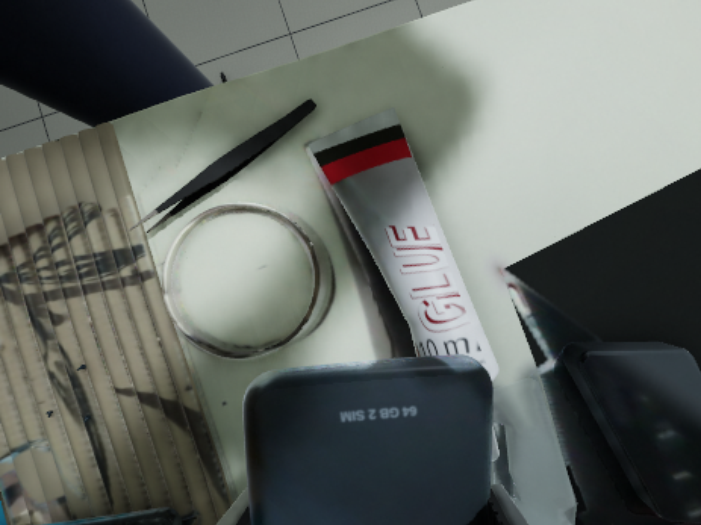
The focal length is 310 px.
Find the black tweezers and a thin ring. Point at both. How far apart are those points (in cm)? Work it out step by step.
Black tweezers: at (194, 192), depth: about 17.1 cm
Thin ring: at (194, 336), depth: about 16.5 cm
Gap in the image plane: about 7.9 cm
Depth gap = 17.1 - 16.5 = 0.6 cm
Total distance = sqrt(gap in the image plane^2 + depth gap^2) = sqrt(7.9^2 + 0.6^2) = 7.9 cm
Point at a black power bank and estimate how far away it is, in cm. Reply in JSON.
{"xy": [657, 425], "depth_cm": 15.0}
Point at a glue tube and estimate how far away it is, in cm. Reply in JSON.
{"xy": [417, 268], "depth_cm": 14.2}
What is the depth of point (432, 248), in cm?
14.6
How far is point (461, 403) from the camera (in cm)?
9.8
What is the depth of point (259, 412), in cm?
9.0
